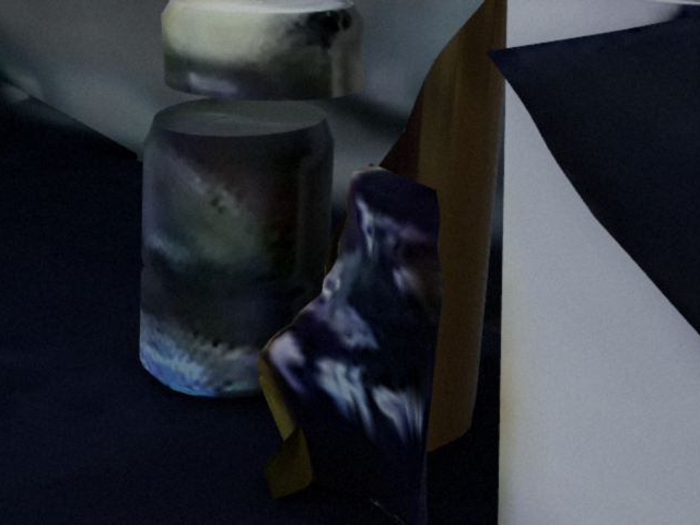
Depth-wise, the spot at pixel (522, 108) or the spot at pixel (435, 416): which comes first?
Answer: The spot at pixel (522, 108) is the nearer one.
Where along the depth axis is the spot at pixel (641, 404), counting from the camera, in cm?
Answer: 26.3 cm.
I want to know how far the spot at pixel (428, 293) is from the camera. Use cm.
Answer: I'd say 27.8 cm.
